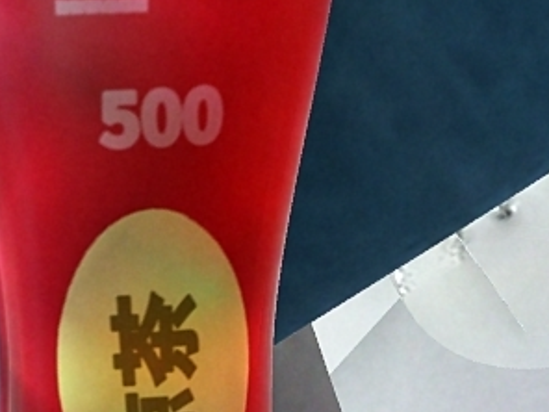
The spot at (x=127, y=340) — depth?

about 0.122 metres

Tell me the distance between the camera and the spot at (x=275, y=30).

about 0.103 metres

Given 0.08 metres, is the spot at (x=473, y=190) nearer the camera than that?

nope

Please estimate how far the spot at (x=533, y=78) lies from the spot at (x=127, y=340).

about 0.113 metres

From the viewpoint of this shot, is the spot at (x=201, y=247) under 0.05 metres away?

nope

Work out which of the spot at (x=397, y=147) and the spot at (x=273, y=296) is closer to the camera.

the spot at (x=273, y=296)

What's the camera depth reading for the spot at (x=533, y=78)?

about 0.177 metres

